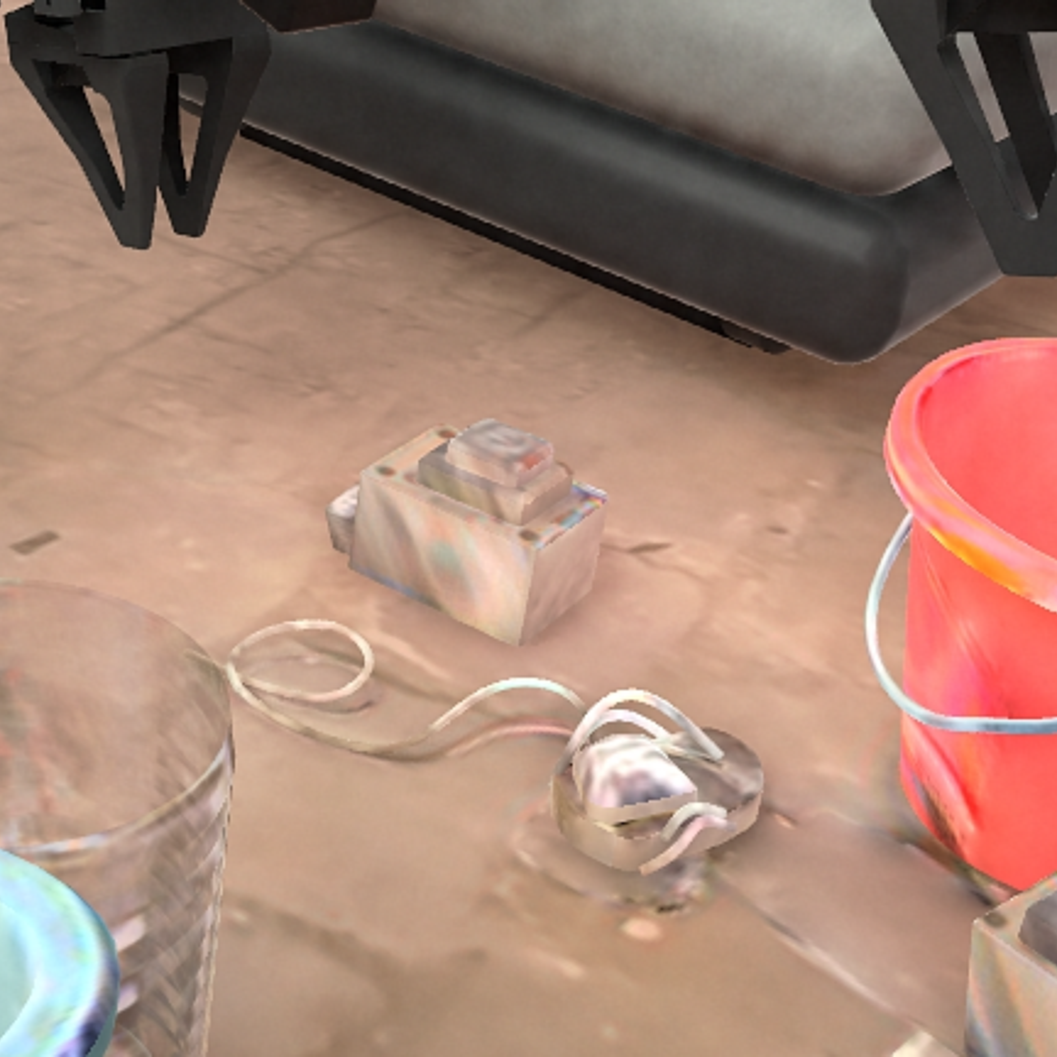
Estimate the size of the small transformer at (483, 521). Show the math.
Real size: about 9.0 cm
Opposite edges: (367, 467), (594, 573)
Size in pixels = sqrt((594 - 367)^2 + (573 - 467)^2) = 251 px
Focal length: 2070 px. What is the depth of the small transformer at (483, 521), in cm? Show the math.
Distance from the camera = focal length * real size / size in pixels = 2070 * 9.0 / 251 = 74.2 cm
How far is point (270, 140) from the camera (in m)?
1.081
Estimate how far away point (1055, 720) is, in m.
0.569
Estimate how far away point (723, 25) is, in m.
0.844
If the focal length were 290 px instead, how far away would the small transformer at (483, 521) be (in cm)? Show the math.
Distance from the camera = focal length * real size / size in pixels = 290 * 9.0 / 251 = 10.4 cm
